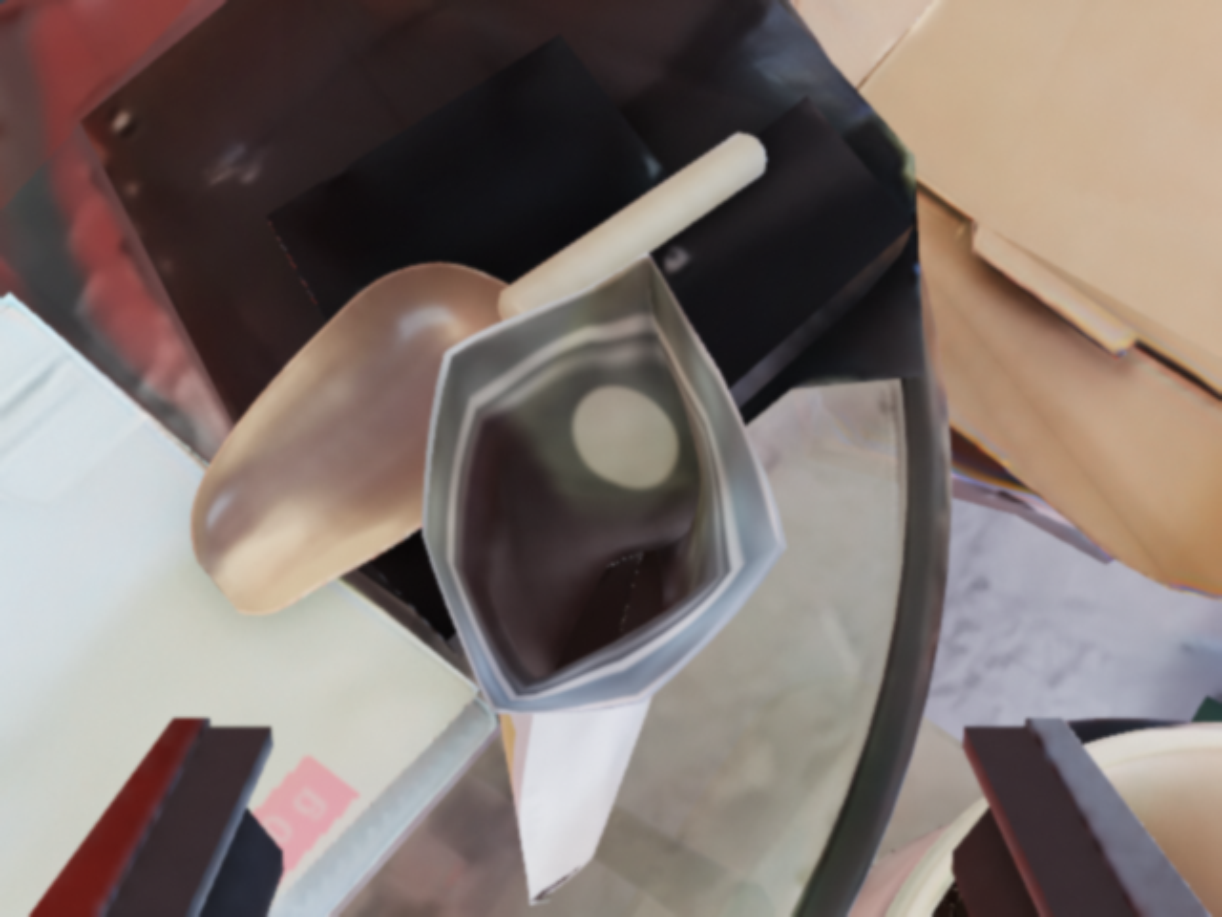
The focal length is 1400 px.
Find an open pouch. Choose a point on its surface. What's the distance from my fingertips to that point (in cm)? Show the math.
Where the fingertips would meet: pixel (617, 741), depth ≈ 18.3 cm
Open pouch: pixel (543, 472), depth ≈ 27.9 cm
Ahead = object depth − fingertip depth = 27.9 − 18.3 = 9.6 cm
Right of the fingertips ≈ -1.4 cm
Down from the fingertips ≈ -3.4 cm
Straight-line distance = √(ahead² + right² + down²) = √(9.6² + (-1.4)² + (-3.4)²) = 10.3 cm
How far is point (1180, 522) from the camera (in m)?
0.595
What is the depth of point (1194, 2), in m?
0.652
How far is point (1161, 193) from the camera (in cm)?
62.6
